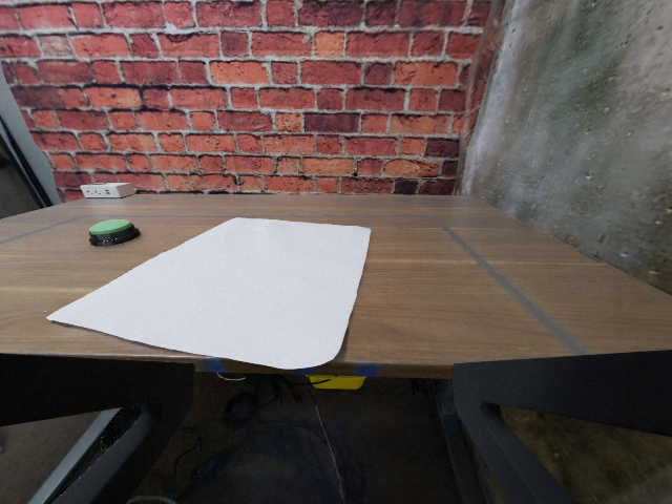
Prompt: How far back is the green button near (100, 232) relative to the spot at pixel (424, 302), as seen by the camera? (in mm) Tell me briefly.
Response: Around 160 millimetres deeper.

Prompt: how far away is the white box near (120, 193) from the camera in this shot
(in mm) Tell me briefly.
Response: About 856 millimetres.

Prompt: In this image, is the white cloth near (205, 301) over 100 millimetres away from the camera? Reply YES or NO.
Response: YES

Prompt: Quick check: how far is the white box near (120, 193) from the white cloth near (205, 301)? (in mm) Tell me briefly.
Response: About 866 millimetres apart.

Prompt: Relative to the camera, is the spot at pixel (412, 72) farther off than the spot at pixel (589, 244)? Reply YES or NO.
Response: YES

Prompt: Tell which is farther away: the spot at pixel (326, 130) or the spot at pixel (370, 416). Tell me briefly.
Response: The spot at pixel (370, 416) is further.

